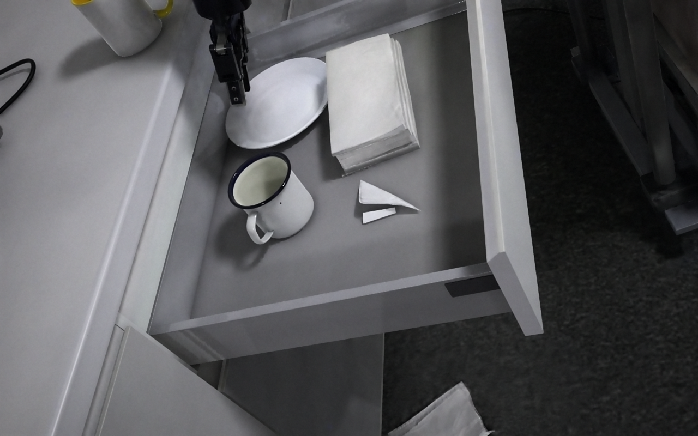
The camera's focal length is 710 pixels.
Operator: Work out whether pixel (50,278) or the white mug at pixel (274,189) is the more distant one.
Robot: white mug at pixel (274,189)
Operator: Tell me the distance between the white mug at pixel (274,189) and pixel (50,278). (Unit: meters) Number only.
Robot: 0.317
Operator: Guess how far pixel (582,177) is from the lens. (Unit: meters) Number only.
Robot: 1.659
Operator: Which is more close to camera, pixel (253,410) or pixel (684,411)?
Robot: pixel (253,410)
